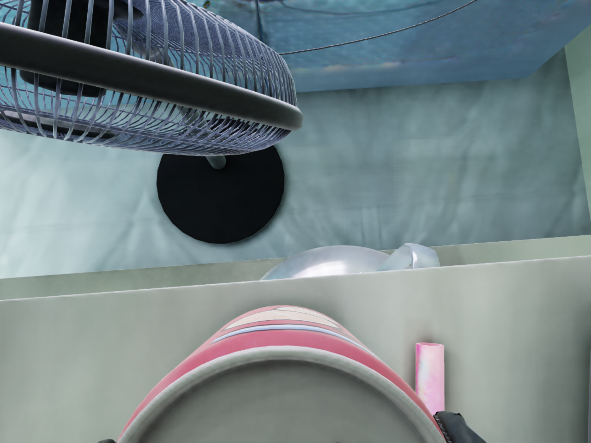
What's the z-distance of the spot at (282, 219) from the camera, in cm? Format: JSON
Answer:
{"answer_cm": 148.5}
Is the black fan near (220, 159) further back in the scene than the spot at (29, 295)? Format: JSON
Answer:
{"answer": true}
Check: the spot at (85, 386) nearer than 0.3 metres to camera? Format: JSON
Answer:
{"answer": true}
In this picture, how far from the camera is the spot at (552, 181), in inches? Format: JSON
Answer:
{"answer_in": 59.6}
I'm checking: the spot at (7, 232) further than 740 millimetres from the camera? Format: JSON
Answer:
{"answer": true}
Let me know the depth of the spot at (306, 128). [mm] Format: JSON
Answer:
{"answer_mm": 1523}
